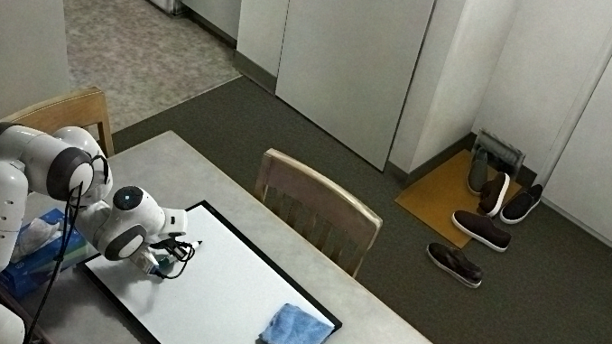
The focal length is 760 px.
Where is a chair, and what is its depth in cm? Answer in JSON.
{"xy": [357, 215], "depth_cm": 219.1}
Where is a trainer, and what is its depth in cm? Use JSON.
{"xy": [461, 266], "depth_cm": 326.0}
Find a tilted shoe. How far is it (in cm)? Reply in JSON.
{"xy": [496, 195], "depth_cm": 358.3}
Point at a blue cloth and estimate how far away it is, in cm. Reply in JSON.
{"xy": [297, 340], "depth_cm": 193.7}
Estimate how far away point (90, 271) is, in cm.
200.4
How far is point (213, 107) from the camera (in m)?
3.82
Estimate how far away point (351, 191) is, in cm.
356.9
